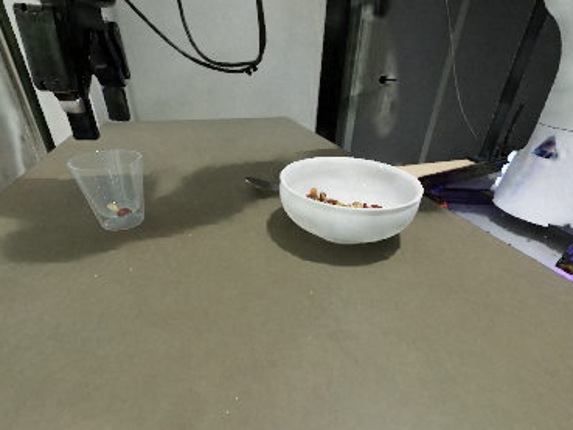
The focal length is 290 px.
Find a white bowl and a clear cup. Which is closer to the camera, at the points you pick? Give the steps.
White bowl: at (396, 210), depth ~ 28.2 cm
Clear cup: at (104, 180), depth ~ 31.6 cm
Compare the depths: 28.2 < 31.6
Answer: white bowl
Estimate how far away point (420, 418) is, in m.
0.182
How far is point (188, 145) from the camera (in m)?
0.701
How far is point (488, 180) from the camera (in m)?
0.699
